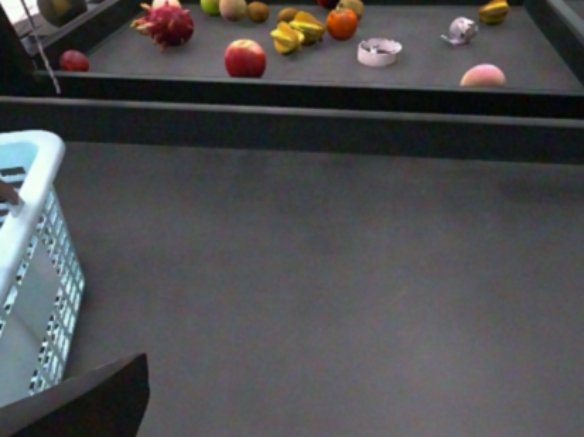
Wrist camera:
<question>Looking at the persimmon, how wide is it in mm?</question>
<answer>72 millimeters</answer>
